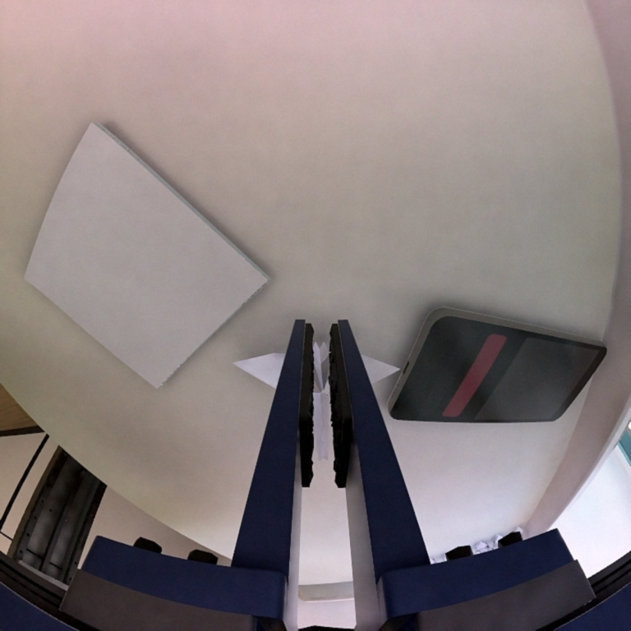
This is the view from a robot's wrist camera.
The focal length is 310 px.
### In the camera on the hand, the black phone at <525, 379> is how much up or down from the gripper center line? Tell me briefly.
You need 40 millimeters down.

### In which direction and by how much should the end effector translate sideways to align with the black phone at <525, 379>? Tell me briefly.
Best guess: 126 millimeters to the right.

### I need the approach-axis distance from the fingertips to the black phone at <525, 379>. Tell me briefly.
33 millimeters in the pointing direction.

